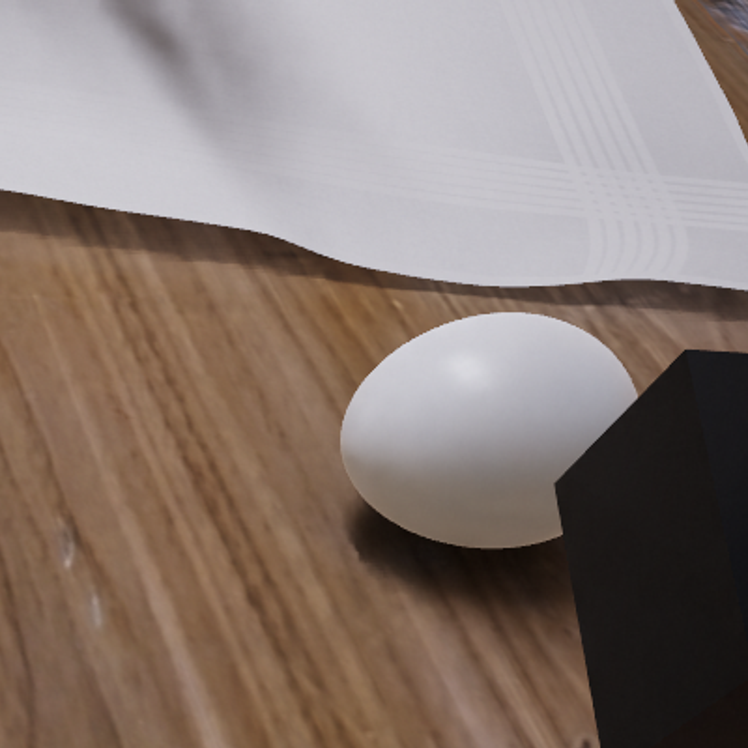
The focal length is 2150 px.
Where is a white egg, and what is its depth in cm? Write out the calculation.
Position in the image: (406, 447)
Edge pixels: (419, 534), (539, 316)
Span in pixels = √((539 - 419)² + (534 - 316)²) = 249 px
Physical span ≈ 4.6 cm
Depth = focal length × physical span / span in pixels = 2150 × 4.6 / 249 = 39.7 cm
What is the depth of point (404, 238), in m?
0.50
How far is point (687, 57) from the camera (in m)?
0.60
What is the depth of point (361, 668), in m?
0.38
